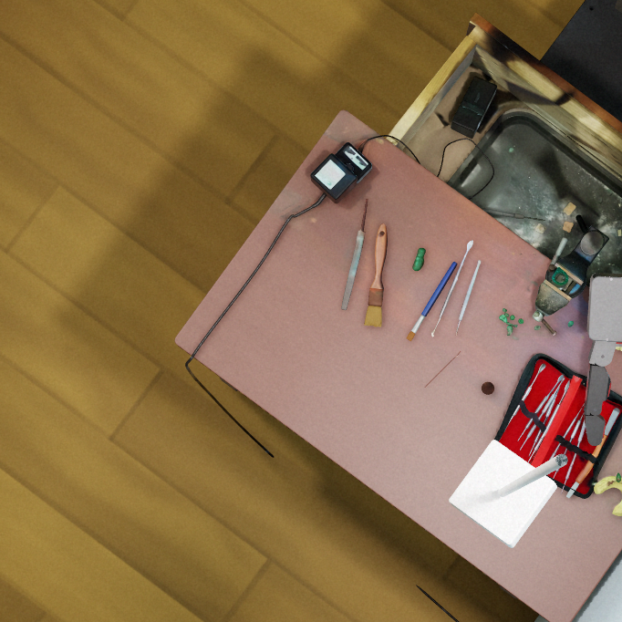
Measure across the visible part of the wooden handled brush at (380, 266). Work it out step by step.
Physical size ≈ 18.3 cm
Opposite edges: (372, 325), (386, 227)
Size in pixels = √((386 − 372)² + (325 − 227)²) = 99 px
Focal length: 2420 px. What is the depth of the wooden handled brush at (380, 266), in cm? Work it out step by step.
Depth = focal length × physical size / size in pixels = 2420 × 18.3 / 99 = 447.3 cm
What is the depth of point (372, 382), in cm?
441.7
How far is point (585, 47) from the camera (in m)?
4.98
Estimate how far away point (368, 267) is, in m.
4.44
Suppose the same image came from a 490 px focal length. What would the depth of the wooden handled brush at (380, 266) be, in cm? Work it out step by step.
Depth = focal length × physical size / size in pixels = 490 × 18.3 / 99 = 90.6 cm
